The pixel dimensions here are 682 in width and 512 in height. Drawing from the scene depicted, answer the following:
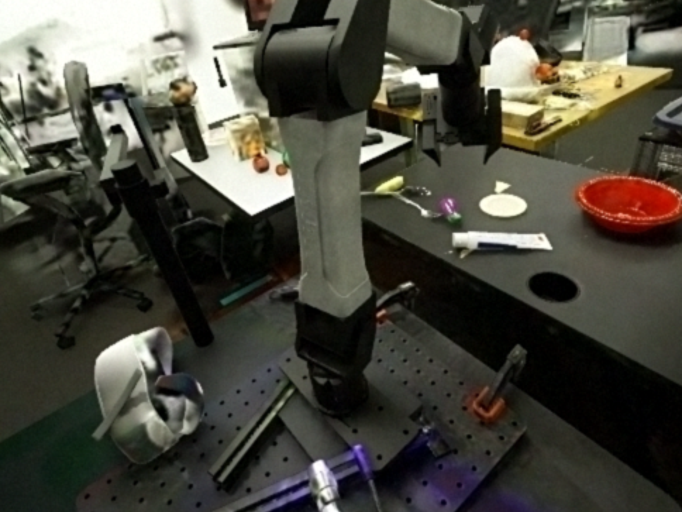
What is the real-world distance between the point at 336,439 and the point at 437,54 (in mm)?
453

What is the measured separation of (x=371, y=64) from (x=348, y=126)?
0.166 ft

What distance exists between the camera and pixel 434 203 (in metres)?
0.96

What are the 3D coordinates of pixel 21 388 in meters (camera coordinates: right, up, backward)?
(-1.317, -0.541, -1.692)

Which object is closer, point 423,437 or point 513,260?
point 423,437

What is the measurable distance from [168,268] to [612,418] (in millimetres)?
708

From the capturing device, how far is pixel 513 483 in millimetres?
457

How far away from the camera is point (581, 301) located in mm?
658

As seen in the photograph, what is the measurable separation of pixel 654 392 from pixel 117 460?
2.363 ft

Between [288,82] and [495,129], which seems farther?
[495,129]

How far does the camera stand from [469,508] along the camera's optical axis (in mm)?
443

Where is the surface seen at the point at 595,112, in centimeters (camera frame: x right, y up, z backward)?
(76.2, 43.4, -120.7)

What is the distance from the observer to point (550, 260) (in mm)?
745

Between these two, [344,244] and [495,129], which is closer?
[344,244]

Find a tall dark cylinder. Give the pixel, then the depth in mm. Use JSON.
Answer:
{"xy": [188, 130], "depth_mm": 1568}

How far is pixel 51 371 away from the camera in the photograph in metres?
1.74

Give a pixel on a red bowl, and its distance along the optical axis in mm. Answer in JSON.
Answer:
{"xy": [616, 202], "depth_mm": 842}

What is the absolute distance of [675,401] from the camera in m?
0.55

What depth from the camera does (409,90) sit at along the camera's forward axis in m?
1.44
